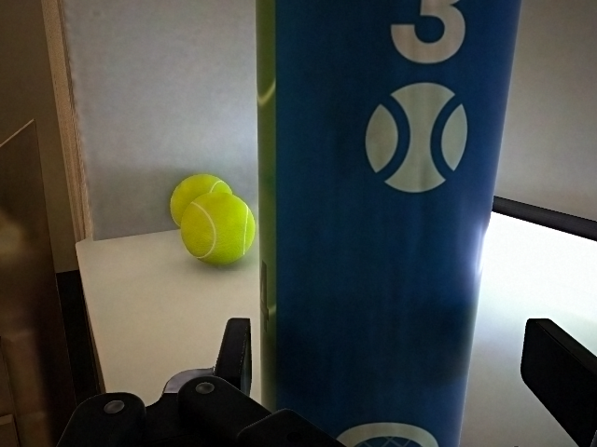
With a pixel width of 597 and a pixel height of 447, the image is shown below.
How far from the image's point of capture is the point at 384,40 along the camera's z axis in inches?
4.31

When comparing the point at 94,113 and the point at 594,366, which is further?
the point at 94,113

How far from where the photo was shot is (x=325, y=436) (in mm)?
86

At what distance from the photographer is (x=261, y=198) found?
14.6 cm

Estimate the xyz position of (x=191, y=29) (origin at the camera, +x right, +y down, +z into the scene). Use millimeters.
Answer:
(-103, -188, 472)

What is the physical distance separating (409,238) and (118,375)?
21.4 centimetres

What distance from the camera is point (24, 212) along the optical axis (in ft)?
2.456

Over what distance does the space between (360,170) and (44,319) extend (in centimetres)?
83.1

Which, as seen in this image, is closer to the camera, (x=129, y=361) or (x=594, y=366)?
(x=594, y=366)

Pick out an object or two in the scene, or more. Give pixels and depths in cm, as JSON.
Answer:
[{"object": "tennis ball", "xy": [206, 219], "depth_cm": 39.5}]

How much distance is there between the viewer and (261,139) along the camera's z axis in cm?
14.0

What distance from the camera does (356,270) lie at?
12.7 centimetres

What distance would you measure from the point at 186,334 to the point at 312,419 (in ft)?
0.612

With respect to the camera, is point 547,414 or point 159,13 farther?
point 159,13

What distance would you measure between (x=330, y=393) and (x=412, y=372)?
0.024 meters

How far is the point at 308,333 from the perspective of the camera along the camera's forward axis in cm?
13.9

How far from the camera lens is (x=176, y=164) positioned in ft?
1.640

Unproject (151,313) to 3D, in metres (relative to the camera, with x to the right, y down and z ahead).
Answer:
(-0.103, 0.063, 0.343)
